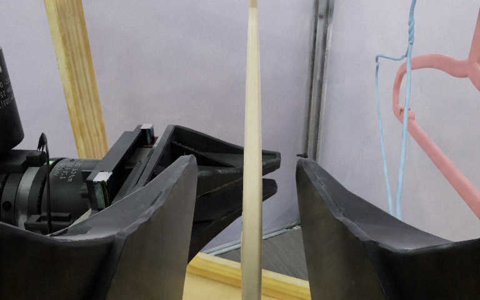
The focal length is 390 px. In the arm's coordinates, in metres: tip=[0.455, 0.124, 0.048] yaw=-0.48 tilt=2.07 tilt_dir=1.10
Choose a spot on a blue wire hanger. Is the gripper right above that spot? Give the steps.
Blue wire hanger: pixel (401, 168)
Going straight down, the gripper lands at: (247, 183)
Offset right in the picture ≈ 0.110 m
Offset up in the picture ≈ 0.119 m
Picture right, in the arm's axes = (cos(yaw), sin(yaw)) = (cos(-0.48), sin(-0.48)) = (0.887, -0.462)
Picture up, in the arm's axes = (-sin(yaw), cos(yaw)) = (0.462, 0.887)
Move = offset right * picture right + offset up * picture up = 0.110 * (0.887, -0.462) + 0.119 * (0.462, 0.887) = (0.153, 0.055) m
New position = tip + move = (0.455, 0.124) + (0.153, 0.055) = (0.608, 0.179) m
Length of the move = sqrt(0.153^2 + 0.055^2) = 0.163 m
Lined up (within 0.02 m)? 0.163 >= 0.02, so no
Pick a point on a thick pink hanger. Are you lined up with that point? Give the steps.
Thick pink hanger: pixel (457, 177)
Going straight down, the gripper lands at: (247, 183)
Offset right in the picture ≈ 0.193 m
Offset up in the picture ≈ 0.188 m
Picture right, in the arm's axes = (cos(yaw), sin(yaw)) = (cos(-0.48), sin(-0.48)) = (0.887, -0.462)
Picture up, in the arm's axes = (-sin(yaw), cos(yaw)) = (0.462, 0.887)
Move = offset right * picture right + offset up * picture up = 0.193 * (0.887, -0.462) + 0.188 * (0.462, 0.887) = (0.258, 0.078) m
New position = tip + move = (0.455, 0.124) + (0.258, 0.078) = (0.713, 0.202) m
Length of the move = sqrt(0.258^2 + 0.078^2) = 0.270 m
Lined up (within 0.02 m)? 0.270 >= 0.02, so no
